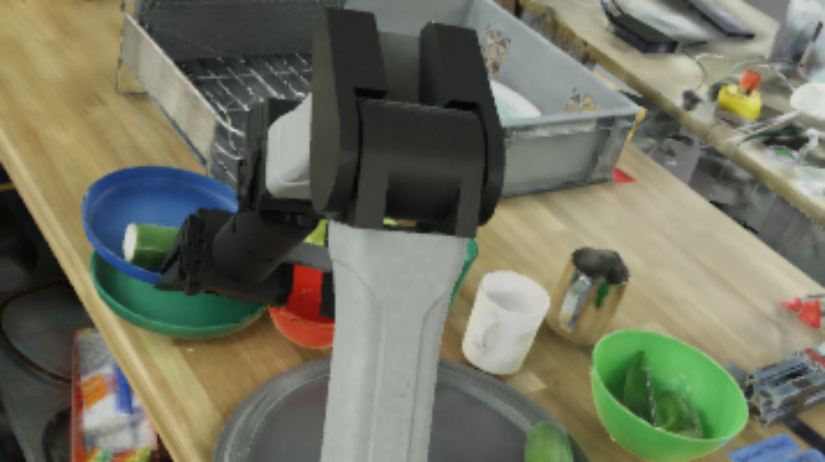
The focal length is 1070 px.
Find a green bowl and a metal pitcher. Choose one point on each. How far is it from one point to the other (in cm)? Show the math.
Green bowl: at (699, 382), depth ≈ 110.1 cm
Metal pitcher: at (576, 313), depth ≈ 115.9 cm
Offset across the image ≈ 13.3 cm
Depth offset = 115.9 - 110.1 = 5.8 cm
Total distance = sqrt(offset across the image^2 + depth offset^2) = sqrt(13.3^2 + 5.8^2) = 14.5 cm
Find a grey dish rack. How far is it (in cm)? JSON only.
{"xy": [181, 93], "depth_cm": 123.3}
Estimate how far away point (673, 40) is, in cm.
205.7
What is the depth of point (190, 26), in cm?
136.6
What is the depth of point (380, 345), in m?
0.546
